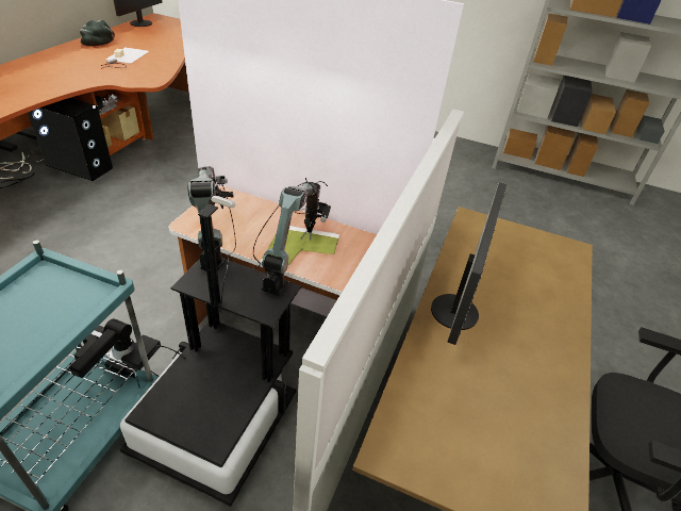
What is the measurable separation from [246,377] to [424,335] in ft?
2.788

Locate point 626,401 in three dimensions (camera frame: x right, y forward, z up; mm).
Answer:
(1219, 2092, -624)

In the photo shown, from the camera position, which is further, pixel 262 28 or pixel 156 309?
pixel 156 309

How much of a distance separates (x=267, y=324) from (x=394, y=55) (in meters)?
1.160

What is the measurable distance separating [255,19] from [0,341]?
1563mm

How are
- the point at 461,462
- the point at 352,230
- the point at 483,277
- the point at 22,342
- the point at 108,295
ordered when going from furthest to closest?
the point at 352,230 > the point at 483,277 > the point at 108,295 > the point at 22,342 > the point at 461,462

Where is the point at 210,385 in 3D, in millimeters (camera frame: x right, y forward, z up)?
(-583, 2192, -583)

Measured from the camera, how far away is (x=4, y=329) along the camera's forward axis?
1758 mm

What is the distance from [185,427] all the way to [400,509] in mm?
994

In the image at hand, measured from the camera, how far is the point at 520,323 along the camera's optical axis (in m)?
2.047

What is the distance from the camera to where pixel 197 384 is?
2.191 m

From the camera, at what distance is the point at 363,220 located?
2.433 metres

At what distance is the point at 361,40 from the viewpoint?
6.294 feet

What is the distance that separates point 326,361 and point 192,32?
1.756 meters

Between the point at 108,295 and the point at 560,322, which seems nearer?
the point at 108,295

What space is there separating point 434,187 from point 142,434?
5.275 feet

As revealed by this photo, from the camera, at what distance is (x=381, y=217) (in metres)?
2.379

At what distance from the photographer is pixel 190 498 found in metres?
2.107

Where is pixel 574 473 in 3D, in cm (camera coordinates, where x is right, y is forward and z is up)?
(74.5, 156.4, -69.4)

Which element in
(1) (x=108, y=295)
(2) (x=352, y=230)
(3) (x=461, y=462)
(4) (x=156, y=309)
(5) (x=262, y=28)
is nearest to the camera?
(3) (x=461, y=462)

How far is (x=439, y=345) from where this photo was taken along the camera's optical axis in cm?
192.0

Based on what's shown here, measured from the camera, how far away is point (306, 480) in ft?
4.719

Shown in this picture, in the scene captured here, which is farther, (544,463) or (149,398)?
(149,398)
